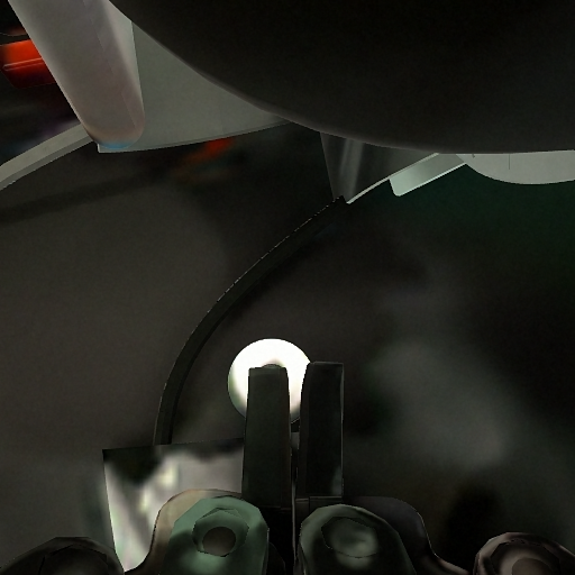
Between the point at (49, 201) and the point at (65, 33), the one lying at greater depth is the point at (49, 201).
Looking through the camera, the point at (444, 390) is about 6.3 inches away.
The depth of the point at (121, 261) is 6.5 inches.
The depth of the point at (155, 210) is 6.7 inches.
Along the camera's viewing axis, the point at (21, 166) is 5.9 inches out.
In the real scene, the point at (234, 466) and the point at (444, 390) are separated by 2.2 inches, point to point.
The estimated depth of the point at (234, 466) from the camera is 6.0 inches.
